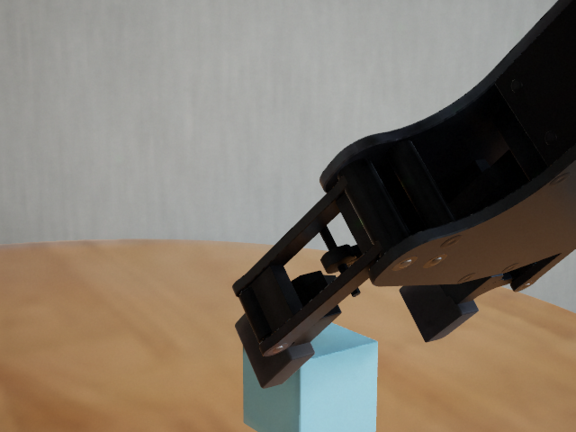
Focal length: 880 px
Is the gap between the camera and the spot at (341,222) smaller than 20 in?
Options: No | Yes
No
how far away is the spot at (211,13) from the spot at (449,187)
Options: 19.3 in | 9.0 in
19.3 in
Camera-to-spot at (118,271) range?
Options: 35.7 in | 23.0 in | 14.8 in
23.0 in
